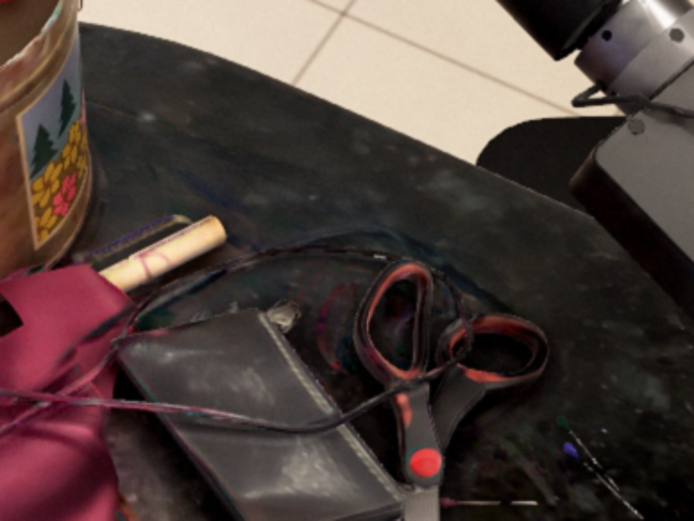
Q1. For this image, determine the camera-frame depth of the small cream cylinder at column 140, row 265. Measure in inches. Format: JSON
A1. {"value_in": 25.6}

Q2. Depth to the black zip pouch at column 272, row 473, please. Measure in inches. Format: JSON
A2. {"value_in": 23.2}

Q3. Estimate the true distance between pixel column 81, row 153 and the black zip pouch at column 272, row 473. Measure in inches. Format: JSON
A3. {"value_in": 6.5}

